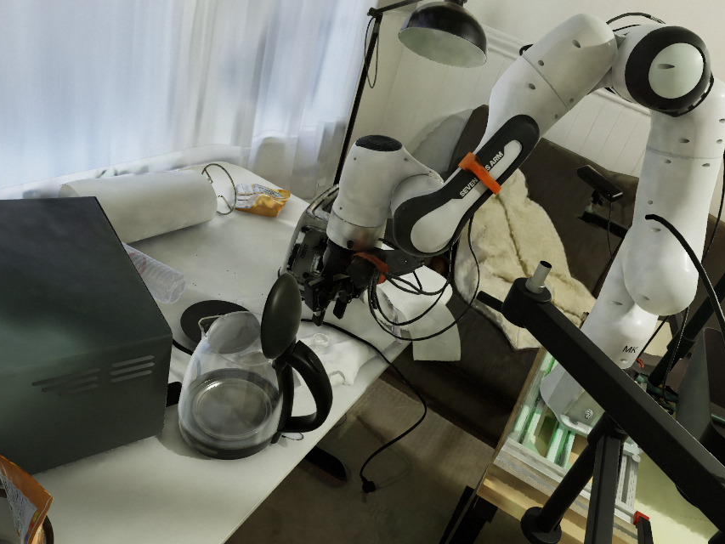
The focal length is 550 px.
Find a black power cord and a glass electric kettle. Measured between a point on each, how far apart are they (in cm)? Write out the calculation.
Black power cord: pixel (366, 484), depth ≈ 124.6 cm
Glass electric kettle: pixel (237, 395), depth ≈ 72.4 cm
Gap across the image ≈ 34.5 cm
Depth gap = 124.6 - 72.4 = 52.2 cm
Distance = √(gap across the image² + depth gap²) = √(34.5² + 52.2²) = 62.6 cm
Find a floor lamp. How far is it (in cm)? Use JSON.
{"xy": [446, 36], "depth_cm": 127.3}
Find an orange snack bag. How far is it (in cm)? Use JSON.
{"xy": [25, 509], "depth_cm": 53.8}
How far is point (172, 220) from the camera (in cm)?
116.9
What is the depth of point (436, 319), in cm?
122.5
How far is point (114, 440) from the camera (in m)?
0.72
